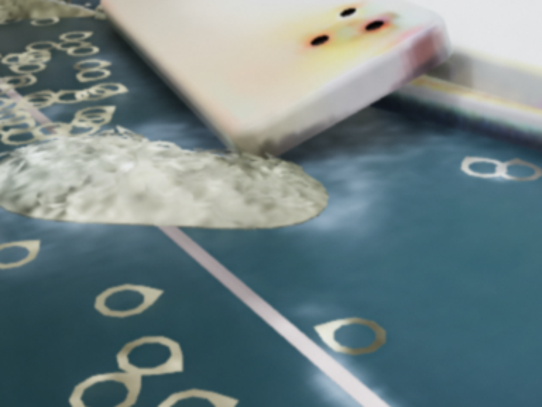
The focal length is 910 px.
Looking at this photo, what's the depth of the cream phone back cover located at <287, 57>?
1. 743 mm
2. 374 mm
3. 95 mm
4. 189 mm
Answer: 4.
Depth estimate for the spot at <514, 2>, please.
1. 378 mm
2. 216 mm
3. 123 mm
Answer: 2.
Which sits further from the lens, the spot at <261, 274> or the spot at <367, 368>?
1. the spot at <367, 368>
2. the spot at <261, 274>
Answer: 2.
